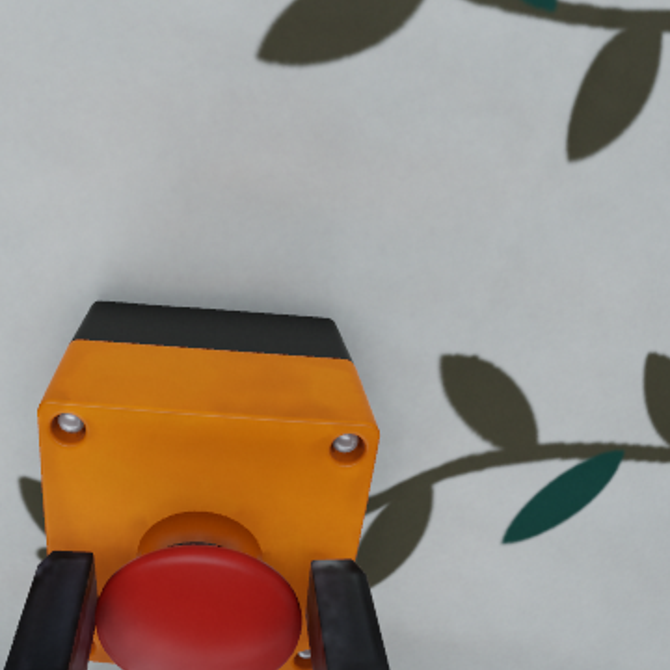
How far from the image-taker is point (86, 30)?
16.9cm

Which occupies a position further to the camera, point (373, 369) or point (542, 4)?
point (373, 369)

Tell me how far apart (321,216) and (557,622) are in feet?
0.620

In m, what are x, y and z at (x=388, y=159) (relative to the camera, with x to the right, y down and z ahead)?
(0.015, -0.047, 0.193)

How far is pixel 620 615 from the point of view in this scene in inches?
10.85

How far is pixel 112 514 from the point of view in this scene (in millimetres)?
152

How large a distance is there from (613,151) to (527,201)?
0.103 feet

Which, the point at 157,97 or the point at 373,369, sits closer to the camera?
the point at 157,97

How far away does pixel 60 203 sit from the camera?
185 mm

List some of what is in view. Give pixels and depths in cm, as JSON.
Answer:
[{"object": "orange button box", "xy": [274, 406], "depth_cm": 15.2}]

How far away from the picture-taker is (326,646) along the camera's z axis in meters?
0.121

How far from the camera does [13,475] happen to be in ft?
0.707

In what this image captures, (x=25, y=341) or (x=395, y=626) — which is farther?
(x=395, y=626)

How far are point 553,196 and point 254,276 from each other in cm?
8.9

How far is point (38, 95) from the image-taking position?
0.173 m

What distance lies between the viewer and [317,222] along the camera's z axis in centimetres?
19.8

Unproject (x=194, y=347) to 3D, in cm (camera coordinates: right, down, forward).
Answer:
(-3.4, 0.3, 17.5)

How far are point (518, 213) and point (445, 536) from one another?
112mm
